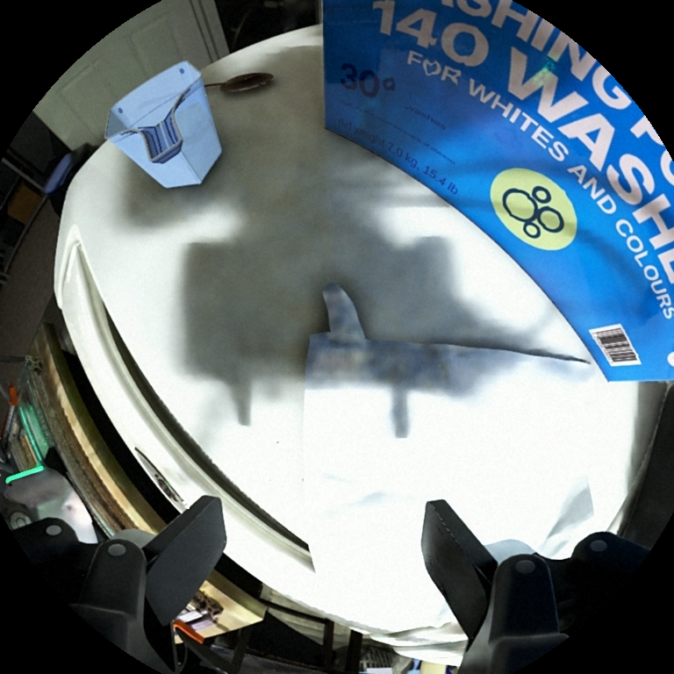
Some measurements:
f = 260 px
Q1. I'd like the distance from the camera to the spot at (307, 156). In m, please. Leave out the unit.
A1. 0.142

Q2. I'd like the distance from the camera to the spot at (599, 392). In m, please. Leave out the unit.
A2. 0.122

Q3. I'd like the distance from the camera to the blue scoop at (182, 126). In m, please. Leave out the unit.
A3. 0.094

